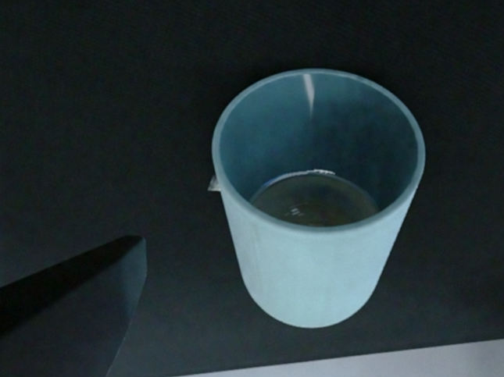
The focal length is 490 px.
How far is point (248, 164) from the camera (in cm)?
20.2
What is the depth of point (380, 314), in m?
0.377
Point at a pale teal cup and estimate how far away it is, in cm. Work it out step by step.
Location: (287, 147)
Endpoints: (255, 301), (351, 73)
Apparent size = √((351 − 255)² + (301 − 73)²) = 247 px
True size ≈ 10.2 cm
Distance = focal length × true size ÷ apparent size = 490 × 10.2 ÷ 247 = 20.2 cm
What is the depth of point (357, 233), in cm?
14.5
